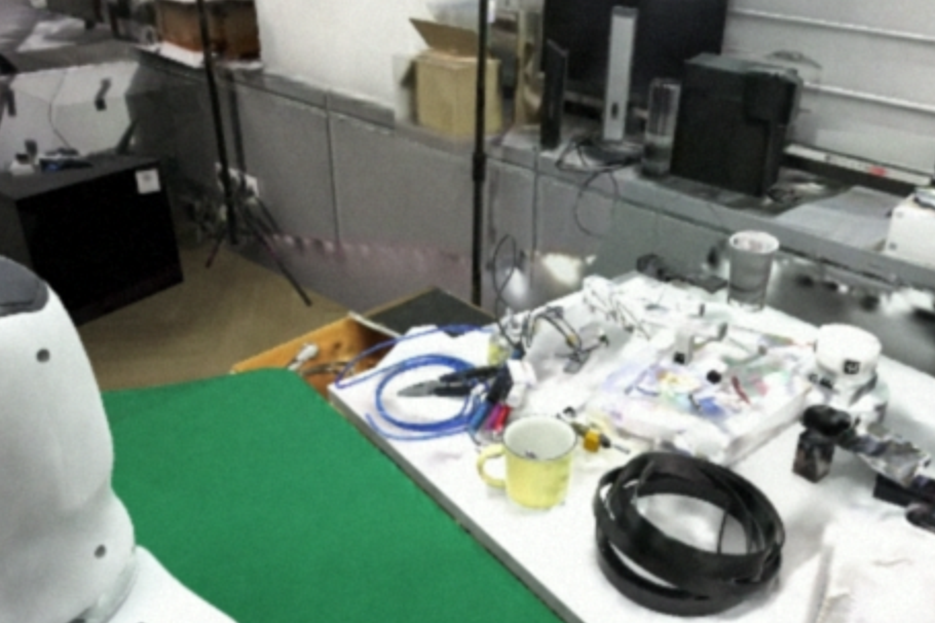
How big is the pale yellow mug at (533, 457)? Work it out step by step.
Actual size ≈ 11.7 cm
Endpoints: (509, 495), (560, 418)
Size in pixels = √((560 − 509)² + (495 − 418)²) = 92 px
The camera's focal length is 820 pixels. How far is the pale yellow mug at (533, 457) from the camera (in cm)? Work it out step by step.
Distance = focal length × actual size ÷ size in pixels = 820 × 11.7 ÷ 92 = 104.3 cm
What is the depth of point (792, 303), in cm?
185.8
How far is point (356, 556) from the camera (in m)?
0.93
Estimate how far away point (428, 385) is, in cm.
126.4
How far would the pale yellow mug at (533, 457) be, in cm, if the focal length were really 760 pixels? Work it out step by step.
Distance = focal length × actual size ÷ size in pixels = 760 × 11.7 ÷ 92 = 96.7 cm
